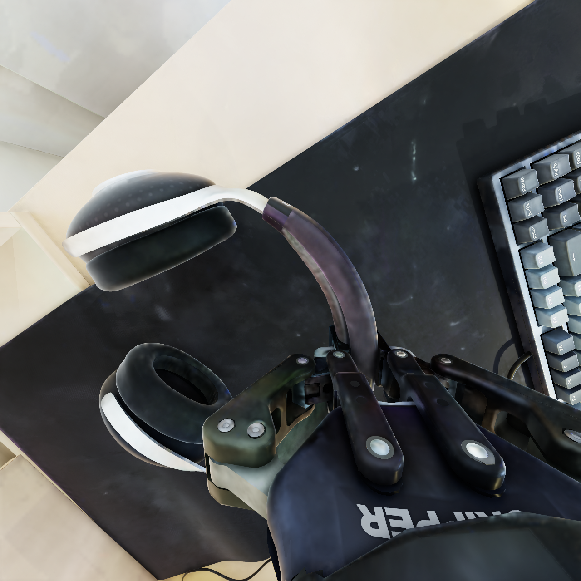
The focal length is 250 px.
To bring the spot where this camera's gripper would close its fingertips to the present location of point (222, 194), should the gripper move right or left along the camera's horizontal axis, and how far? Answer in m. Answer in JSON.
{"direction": "left", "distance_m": 0.079}

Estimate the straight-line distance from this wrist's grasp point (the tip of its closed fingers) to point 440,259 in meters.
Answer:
0.14

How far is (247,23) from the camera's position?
200 mm

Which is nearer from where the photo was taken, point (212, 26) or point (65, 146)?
point (212, 26)

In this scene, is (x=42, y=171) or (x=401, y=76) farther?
(x=42, y=171)

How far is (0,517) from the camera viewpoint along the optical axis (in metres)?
0.28

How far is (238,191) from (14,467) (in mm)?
457

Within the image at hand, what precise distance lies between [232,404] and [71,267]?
282 millimetres

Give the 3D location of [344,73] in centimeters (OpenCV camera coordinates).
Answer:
(4.5, -18.1, 20.6)

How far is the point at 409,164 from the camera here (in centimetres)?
21.8

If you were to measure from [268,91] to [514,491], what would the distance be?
27.7 cm

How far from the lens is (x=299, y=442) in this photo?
6.17 inches

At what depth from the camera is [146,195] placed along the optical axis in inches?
4.95

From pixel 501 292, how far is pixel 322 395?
235 millimetres

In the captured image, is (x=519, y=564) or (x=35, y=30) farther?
(x=35, y=30)

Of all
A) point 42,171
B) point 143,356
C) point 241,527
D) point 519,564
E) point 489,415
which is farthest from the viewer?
point 42,171

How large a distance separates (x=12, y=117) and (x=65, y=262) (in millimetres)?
623

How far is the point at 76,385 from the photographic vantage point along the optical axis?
285 millimetres

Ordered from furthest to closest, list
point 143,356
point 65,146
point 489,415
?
1. point 65,146
2. point 143,356
3. point 489,415

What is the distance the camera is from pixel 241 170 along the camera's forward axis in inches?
9.07

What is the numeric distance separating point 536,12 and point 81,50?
70.5cm

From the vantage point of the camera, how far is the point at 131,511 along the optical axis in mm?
339

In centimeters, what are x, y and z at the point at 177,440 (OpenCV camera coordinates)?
(-7.6, 10.2, 16.7)

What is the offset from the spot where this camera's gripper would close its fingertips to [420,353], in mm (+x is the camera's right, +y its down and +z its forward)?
(100, 36, 99)

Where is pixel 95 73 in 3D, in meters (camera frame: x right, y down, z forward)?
(-0.419, -0.466, 0.530)

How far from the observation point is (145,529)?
1.139 feet

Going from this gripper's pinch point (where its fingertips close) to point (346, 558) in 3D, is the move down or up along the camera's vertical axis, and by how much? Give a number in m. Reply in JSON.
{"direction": "down", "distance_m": 0.021}
